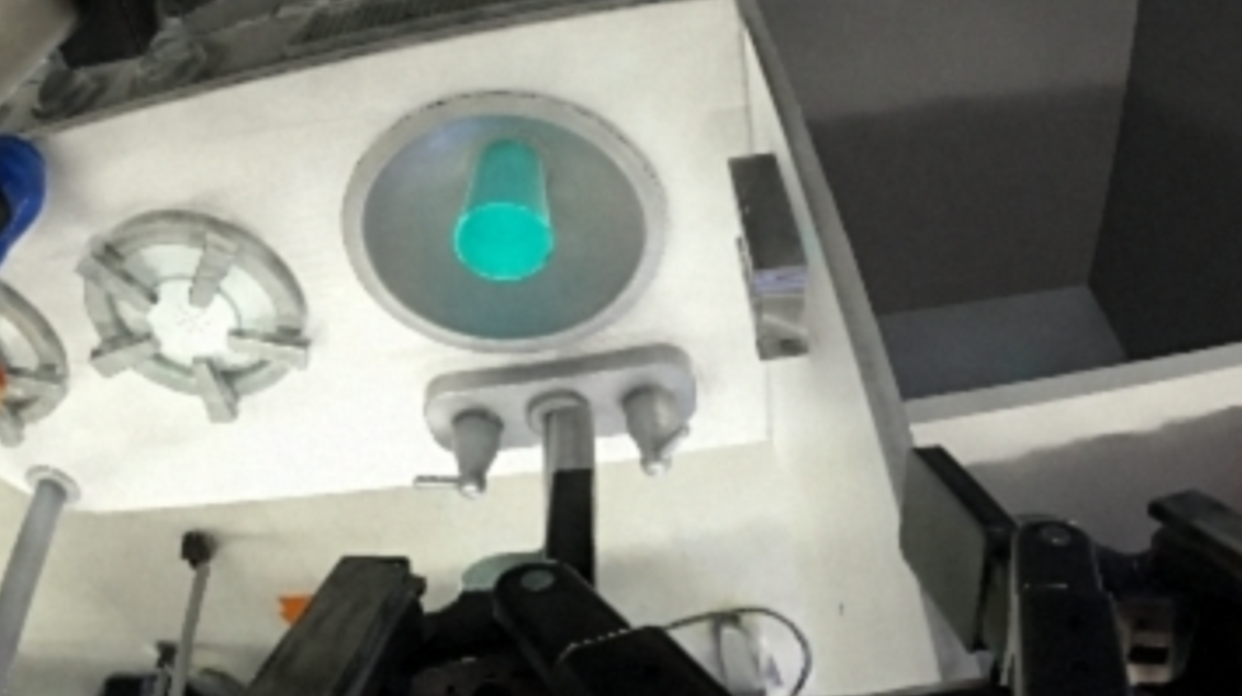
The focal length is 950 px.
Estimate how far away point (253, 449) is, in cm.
58.8
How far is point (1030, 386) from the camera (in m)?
0.257
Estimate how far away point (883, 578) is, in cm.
23.8
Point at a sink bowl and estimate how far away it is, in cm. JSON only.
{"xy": [393, 232], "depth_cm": 50.6}
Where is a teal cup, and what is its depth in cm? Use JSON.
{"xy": [509, 218], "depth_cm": 51.9}
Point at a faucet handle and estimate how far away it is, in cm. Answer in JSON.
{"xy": [652, 410], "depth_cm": 52.2}
